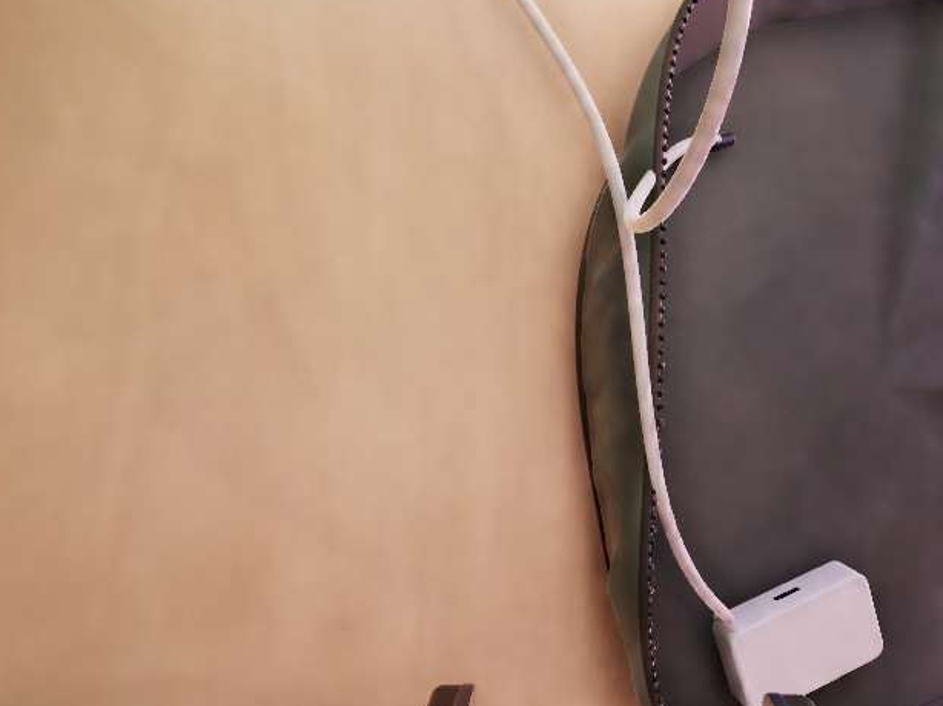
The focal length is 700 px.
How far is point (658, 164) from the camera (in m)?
0.157
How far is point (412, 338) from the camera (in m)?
0.171
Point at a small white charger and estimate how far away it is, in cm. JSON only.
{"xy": [791, 619], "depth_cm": 18.8}
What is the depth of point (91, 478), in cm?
15.0
